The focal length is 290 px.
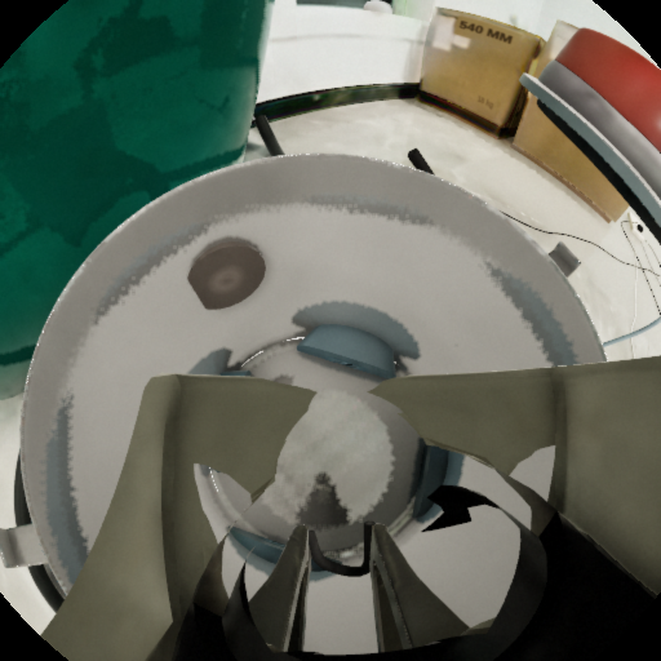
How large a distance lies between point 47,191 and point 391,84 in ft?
4.744

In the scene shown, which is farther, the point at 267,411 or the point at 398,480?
the point at 398,480

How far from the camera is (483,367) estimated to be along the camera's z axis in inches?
8.62

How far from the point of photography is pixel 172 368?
0.767 feet

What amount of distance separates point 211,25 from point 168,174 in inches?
8.15

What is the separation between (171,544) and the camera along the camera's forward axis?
0.015 meters

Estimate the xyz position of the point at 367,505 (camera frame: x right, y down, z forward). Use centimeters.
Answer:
(4.0, 19.2, 27.7)

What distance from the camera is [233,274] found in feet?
0.749

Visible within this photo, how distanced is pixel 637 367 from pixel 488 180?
0.988m

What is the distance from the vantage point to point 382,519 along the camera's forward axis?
0.882 feet

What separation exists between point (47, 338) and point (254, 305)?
0.667 ft

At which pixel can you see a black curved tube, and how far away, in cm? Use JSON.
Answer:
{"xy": [366, 566], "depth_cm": 9.0}

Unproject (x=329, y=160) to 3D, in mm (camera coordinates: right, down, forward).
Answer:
(0, -112, 169)

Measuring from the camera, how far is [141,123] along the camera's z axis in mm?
212

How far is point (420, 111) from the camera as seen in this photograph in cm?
102.0

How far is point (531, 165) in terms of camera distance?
0.857 metres

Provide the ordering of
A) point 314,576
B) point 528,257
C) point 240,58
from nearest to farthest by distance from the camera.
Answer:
1. point 528,257
2. point 314,576
3. point 240,58

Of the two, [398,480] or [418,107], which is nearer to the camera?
[398,480]
